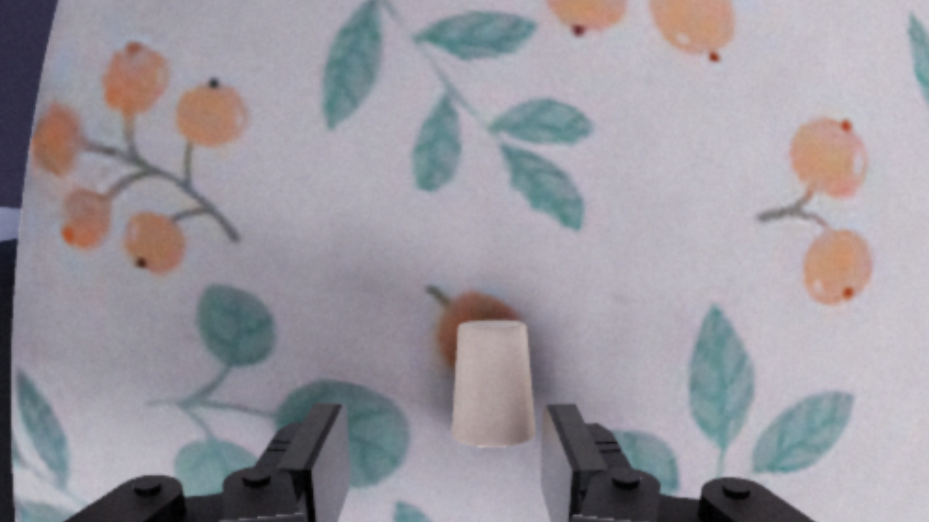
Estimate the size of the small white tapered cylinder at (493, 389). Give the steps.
True span ≈ 2.9 cm
Edge pixels: (493, 320), (493, 446)
Span in the image = 446 - 320 = 126 px
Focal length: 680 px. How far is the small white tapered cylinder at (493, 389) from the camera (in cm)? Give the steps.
Distance = focal length · true span / span in the image = 680 · 2.9 / 126 = 15.7 cm
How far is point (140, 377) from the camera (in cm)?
17.3
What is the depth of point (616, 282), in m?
0.168
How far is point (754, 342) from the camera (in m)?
0.170
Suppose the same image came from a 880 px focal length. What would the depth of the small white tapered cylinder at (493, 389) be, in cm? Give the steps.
Distance = focal length · true span / span in the image = 880 · 2.9 / 126 = 20.3 cm
